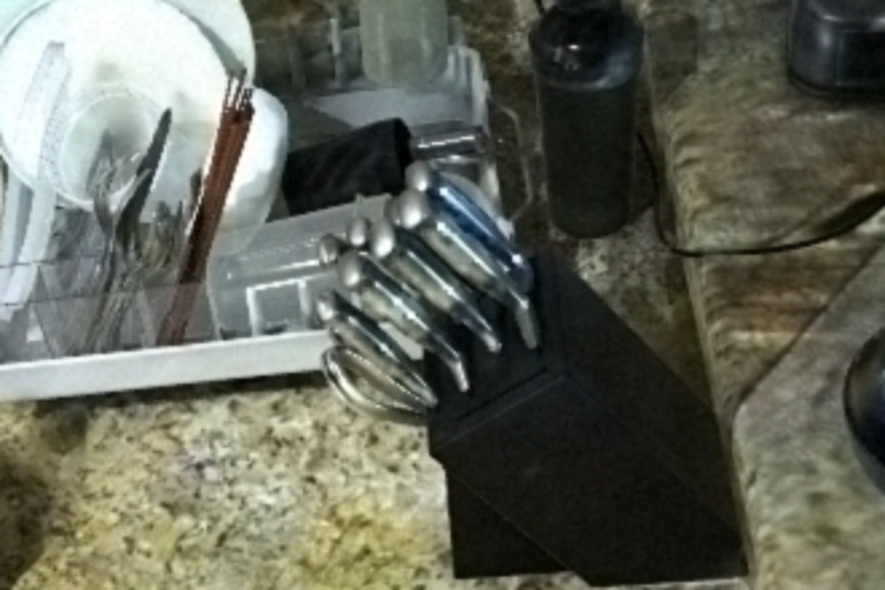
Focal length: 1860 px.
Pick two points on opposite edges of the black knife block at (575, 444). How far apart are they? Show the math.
Actual size ≈ 24.5 cm
Edges: (537, 252), (604, 586)
Size in the image = √((604 - 537)² + (586 - 252)²) = 341 px
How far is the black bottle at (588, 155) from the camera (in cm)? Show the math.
Actual size ≈ 7.5 cm
Edges: (541, 158), (635, 153)
Size in the image = √((635 - 541)² + (158 - 153)²) = 94 px
Depth = focal length · actual size / size in the image = 1860 · 7.5 / 94 = 148.4 cm
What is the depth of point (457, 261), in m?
1.178
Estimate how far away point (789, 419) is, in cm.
125.1
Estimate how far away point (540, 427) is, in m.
1.205
